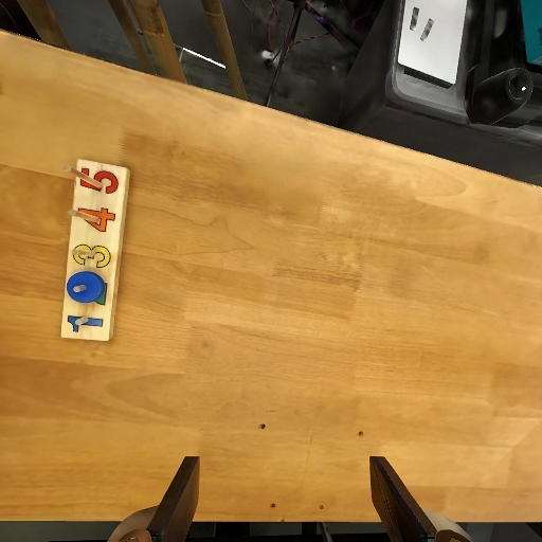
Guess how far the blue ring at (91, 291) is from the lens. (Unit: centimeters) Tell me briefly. Roughly 26.1 cm.
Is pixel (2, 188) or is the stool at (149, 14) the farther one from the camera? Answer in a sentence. The stool at (149, 14) is further.
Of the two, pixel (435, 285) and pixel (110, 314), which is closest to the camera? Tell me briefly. Pixel (110, 314).
